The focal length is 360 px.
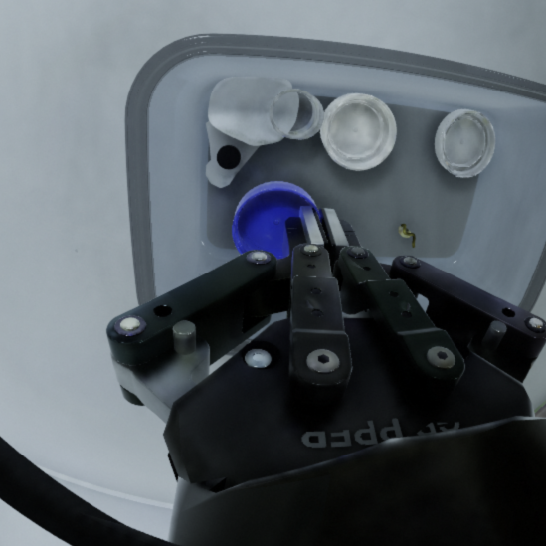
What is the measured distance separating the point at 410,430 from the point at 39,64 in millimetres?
194

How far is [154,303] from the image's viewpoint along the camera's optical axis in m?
0.090

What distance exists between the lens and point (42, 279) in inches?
7.48

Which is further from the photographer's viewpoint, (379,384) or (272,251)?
(272,251)

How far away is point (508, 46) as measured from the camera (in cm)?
12.7

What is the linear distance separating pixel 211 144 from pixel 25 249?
0.431ft

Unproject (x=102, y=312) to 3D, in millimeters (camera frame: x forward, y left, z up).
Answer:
(202, 100, -28)

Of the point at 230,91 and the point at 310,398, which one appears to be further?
the point at 230,91

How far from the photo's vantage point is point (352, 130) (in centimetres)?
14.5

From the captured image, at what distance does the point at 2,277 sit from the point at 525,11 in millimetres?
340

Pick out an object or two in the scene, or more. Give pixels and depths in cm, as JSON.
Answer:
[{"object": "white cap", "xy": [357, 125], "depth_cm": 14.4}]

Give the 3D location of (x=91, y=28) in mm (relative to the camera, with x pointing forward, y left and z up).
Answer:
(117, 79, 104)

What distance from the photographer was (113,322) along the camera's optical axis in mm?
82

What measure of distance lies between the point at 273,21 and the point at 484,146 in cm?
11.4

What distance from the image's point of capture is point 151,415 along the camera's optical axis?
25.9 centimetres

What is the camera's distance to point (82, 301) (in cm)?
19.8

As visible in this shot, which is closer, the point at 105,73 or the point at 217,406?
the point at 217,406

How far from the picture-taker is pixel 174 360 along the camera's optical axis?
3.34 inches
